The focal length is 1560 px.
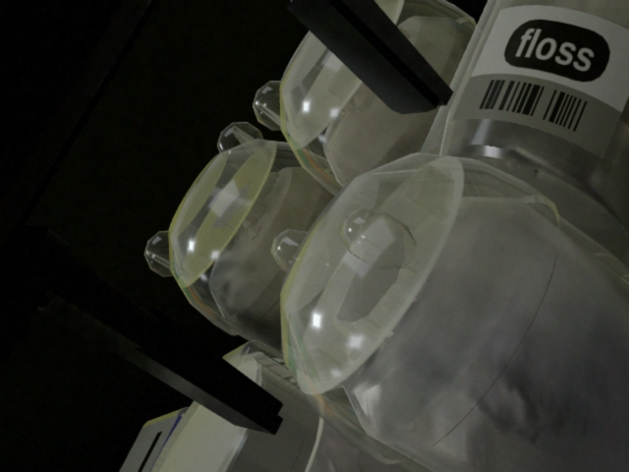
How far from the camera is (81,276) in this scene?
308mm

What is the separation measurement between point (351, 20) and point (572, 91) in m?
0.083

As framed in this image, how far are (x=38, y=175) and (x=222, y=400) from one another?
7.3cm

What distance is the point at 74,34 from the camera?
0.293 metres

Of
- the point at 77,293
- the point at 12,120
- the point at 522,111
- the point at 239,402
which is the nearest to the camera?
the point at 12,120

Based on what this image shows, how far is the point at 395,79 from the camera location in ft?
1.208

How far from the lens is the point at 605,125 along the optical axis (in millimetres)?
409

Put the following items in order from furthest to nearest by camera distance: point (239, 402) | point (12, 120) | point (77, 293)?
point (239, 402) → point (77, 293) → point (12, 120)

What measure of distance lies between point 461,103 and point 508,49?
1.9 centimetres

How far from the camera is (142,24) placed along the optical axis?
312mm

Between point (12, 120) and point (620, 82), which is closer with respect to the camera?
point (12, 120)

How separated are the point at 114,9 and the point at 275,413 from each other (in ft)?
0.327

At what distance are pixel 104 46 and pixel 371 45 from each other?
0.081m

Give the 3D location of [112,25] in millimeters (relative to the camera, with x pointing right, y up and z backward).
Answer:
(-39, 40, -298)

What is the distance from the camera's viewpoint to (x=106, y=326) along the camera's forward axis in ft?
1.028

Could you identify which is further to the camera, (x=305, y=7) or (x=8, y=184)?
(x=305, y=7)

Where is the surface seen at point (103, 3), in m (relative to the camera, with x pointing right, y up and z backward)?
(-0.040, 0.044, -0.297)

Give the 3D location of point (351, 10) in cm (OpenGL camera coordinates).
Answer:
(0.8, 5.1, -35.4)

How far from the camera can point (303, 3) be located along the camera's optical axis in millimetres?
357

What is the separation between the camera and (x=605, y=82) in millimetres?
412

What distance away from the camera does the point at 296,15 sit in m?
0.363

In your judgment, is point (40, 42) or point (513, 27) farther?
point (513, 27)

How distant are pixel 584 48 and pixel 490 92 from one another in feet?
0.090
